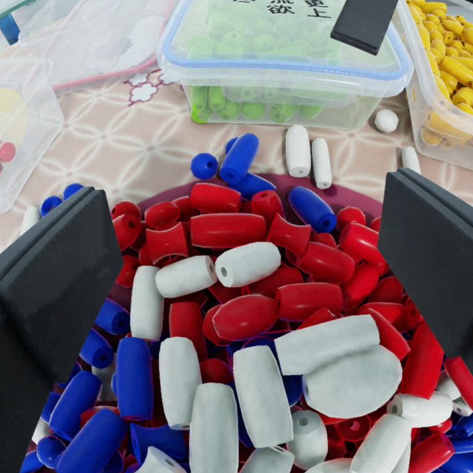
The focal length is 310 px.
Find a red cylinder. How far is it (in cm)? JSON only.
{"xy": [262, 312], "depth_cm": 10.3}
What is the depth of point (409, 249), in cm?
6.2
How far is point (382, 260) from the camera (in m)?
0.139
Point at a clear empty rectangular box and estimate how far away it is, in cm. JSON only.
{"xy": [98, 24], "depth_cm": 15.6}
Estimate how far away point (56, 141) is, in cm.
18.6
